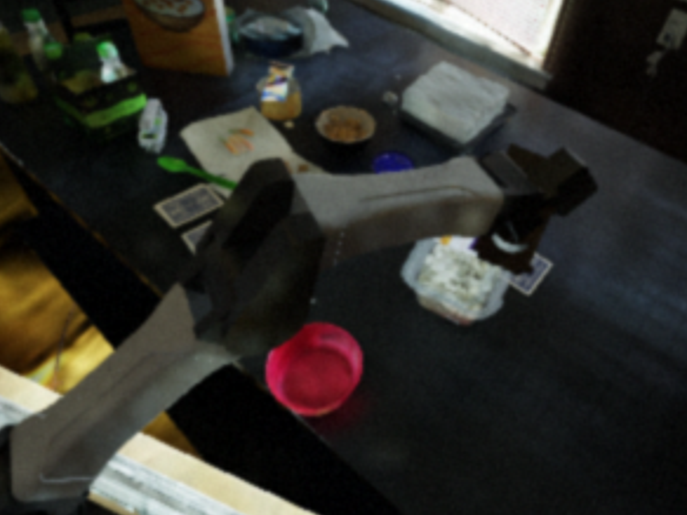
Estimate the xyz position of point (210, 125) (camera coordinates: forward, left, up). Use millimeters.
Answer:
(1033, 256, 275)

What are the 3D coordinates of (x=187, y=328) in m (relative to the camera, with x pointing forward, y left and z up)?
(0.396, 0.109, -0.048)

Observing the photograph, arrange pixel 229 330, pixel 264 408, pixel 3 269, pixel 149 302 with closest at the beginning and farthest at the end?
pixel 229 330
pixel 264 408
pixel 149 302
pixel 3 269

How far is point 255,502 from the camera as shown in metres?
0.62

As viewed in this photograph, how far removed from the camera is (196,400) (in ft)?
3.31

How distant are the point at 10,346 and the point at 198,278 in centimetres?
143.9

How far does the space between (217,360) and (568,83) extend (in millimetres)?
1637

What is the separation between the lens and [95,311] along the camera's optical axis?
113.7 centimetres

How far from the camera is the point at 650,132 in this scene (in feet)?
4.86

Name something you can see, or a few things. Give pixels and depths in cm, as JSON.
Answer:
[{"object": "pink bowl", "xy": [295, 375], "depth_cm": 69.9}]

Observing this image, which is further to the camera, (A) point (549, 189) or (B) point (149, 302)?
(B) point (149, 302)

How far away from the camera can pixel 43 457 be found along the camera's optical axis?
17.26 inches

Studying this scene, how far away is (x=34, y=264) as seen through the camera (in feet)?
5.83

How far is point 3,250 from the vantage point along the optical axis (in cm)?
181.4

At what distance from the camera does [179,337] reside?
1.302 ft

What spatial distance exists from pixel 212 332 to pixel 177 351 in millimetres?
32

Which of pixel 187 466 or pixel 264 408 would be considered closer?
pixel 187 466

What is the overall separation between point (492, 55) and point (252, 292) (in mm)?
1697
